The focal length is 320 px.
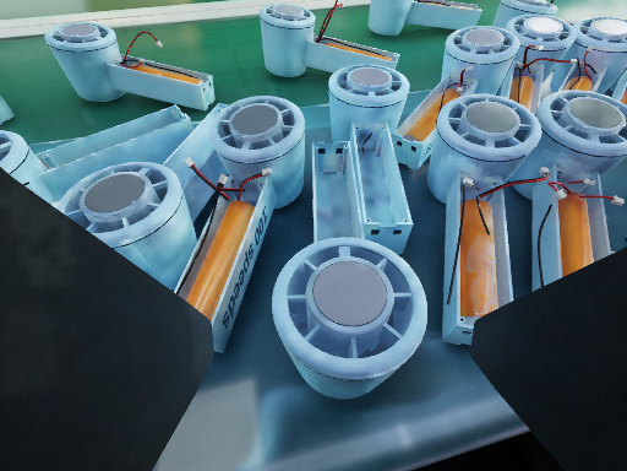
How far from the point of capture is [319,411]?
0.149 metres

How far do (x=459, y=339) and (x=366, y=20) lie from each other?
0.512 m

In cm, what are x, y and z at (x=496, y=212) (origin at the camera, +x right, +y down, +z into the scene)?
(10.8, -1.3, 18.9)

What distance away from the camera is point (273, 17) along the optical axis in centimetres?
32.5

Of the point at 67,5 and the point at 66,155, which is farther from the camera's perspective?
the point at 67,5

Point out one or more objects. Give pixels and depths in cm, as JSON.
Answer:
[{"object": "fan", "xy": [92, 49], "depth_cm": 29.9}]

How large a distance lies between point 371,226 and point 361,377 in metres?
0.084

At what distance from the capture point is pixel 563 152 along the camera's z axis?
0.636 ft

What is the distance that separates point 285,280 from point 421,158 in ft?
0.573

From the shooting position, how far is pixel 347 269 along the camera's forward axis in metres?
0.126

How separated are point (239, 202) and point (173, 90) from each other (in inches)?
7.94

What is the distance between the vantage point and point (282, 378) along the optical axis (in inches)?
6.24

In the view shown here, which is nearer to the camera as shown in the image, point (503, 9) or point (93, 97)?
point (93, 97)

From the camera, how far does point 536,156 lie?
0.689 feet

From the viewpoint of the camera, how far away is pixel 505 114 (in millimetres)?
193

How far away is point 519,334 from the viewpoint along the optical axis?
0.071 m

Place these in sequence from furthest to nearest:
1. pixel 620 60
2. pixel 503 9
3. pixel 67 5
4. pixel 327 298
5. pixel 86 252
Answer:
pixel 67 5
pixel 503 9
pixel 620 60
pixel 327 298
pixel 86 252

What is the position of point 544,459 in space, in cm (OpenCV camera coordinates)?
(51.4, 49.8, 71.6)
